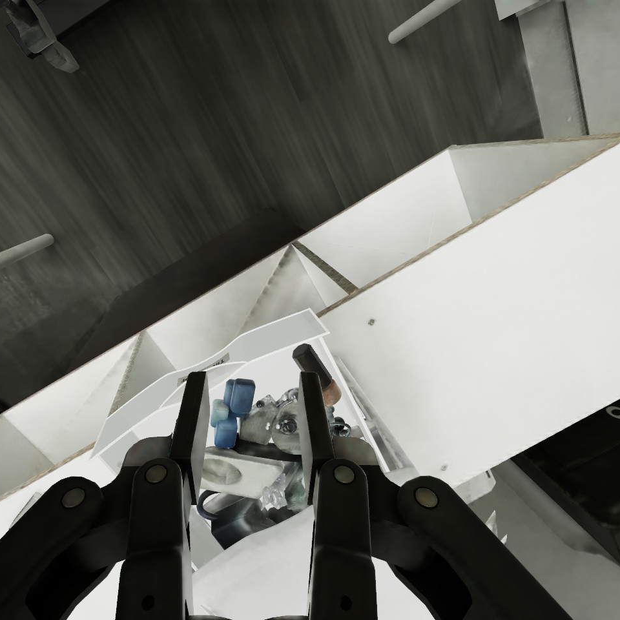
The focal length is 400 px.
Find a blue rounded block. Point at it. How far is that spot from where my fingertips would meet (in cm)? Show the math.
Where the fingertips would meet: at (253, 390), depth: about 14.4 cm
Blue rounded block: at (228, 410), depth: about 26.6 cm
Forward = object depth - fingertip depth = 26.6 - 14.4 = 12.2 cm
Right of the fingertips: about -1.9 cm
Down from the fingertips: about 3.8 cm
Straight-line distance = sqrt(forward^2 + right^2 + down^2) = sqrt(12.2^2 + (-1.9)^2 + 3.8^2) = 12.9 cm
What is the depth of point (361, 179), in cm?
118.8
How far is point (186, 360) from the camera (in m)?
0.718
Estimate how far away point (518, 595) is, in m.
0.076
